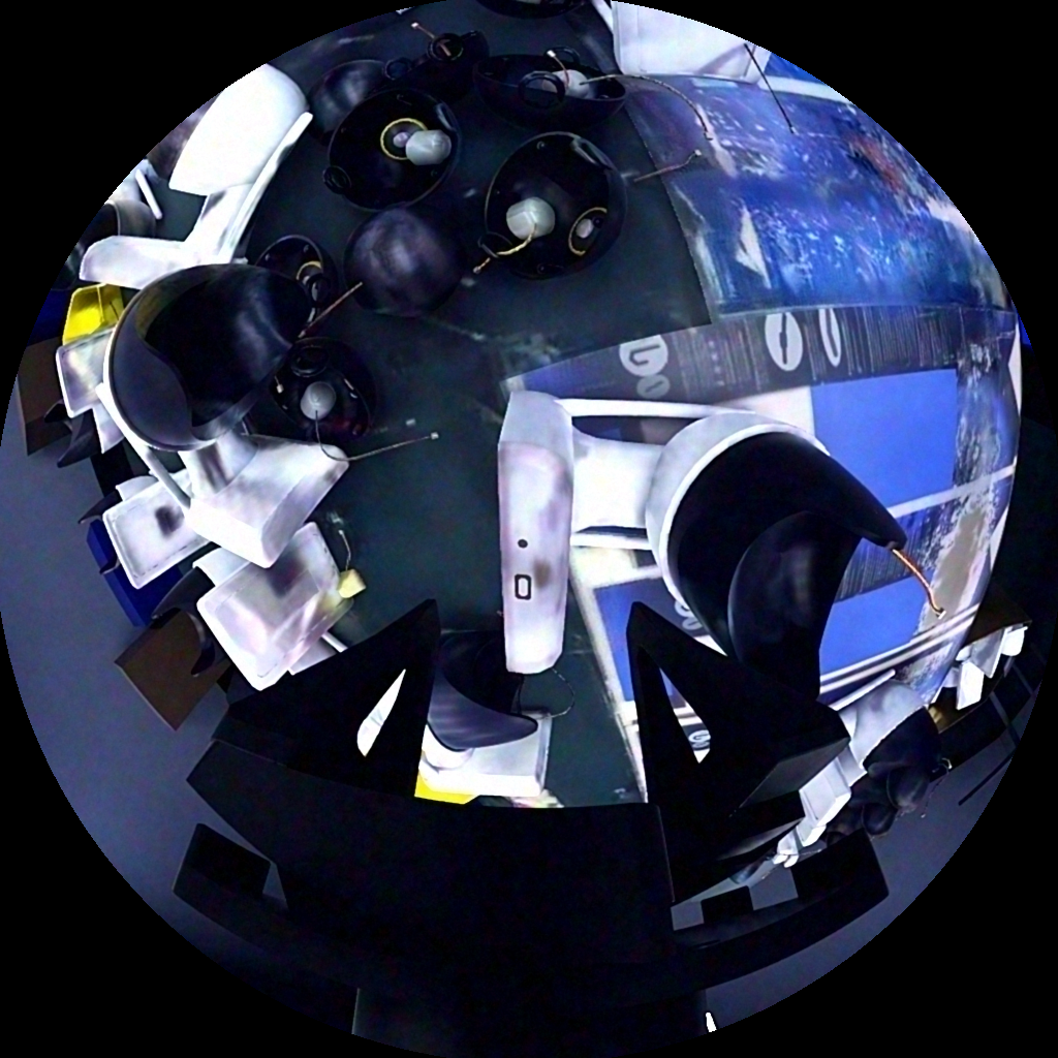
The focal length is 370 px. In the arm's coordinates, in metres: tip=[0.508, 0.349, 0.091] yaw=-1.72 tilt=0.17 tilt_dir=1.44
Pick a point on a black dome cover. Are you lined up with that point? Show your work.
Black dome cover: pixel (584, 227)
Where the gripper would land: (540, 591)
Offset right in the image ≈ 0.003 m
Offset up in the image ≈ 0.154 m
Image right, in the arm's axes = (cos(yaw), sin(yaw)) = (cos(-1.72), sin(-1.72)) = (-0.149, -0.989)
Image up, in the arm's axes = (-sin(yaw), cos(yaw)) = (0.989, -0.149)
Move = offset right × image right + offset up × image up = 0.003 × (-0.149, -0.989) + 0.154 × (0.989, -0.149) = (0.152, -0.026) m
New position = tip + move = (0.508, 0.349) + (0.152, -0.026) = (0.660, 0.323) m
Length of the move = √(0.152² + (-0.026)²) = 0.154 m
Lined up (within 0.02 m)? 0.154 ≥ 0.02, so no
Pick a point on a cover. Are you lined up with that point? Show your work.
Cover: pixel (421, 161)
Where the gripper would land: (540, 591)
Offset right in the image ≈ -0.093 m
Offset up in the image ≈ 0.209 m
Image right, in the arm's axes = (cos(yaw), sin(yaw)) = (cos(-1.72), sin(-1.72)) = (-0.149, -0.989)
Image up, in the arm's axes = (-sin(yaw), cos(yaw)) = (0.989, -0.149)
Move = offset right × image right + offset up × image up = -0.093 × (-0.149, -0.989) + 0.209 × (0.989, -0.149) = (0.221, 0.061) m
New position = tip + move = (0.508, 0.349) + (0.221, 0.061) = (0.729, 0.410) m
Length of the move = √(0.221² + 0.061²) = 0.229 m
Lined up (within 0.02 m)? 0.229 ≥ 0.02, so no
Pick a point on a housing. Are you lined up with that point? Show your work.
Housing: pixel (759, 547)
Where the gripper would land: (540, 591)
Offset right in the image ≈ 0.094 m
Offset up in the image ≈ 0.006 m
Image right, in the arm's axes = (cos(yaw), sin(yaw)) = (cos(-1.72), sin(-1.72)) = (-0.149, -0.989)
Image up, in the arm's axes = (-sin(yaw), cos(yaw)) = (0.989, -0.149)
Move = offset right × image right + offset up × image up = 0.094 × (-0.149, -0.989) + 0.006 × (0.989, -0.149) = (-0.008, -0.094) m
New position = tip + move = (0.508, 0.349) + (-0.008, -0.094) = (0.500, 0.255) m
Length of the move = √((-0.008)² + (-0.094)²) = 0.094 m
Lined up (within 0.02 m)? 0.094 ≥ 0.02, so no
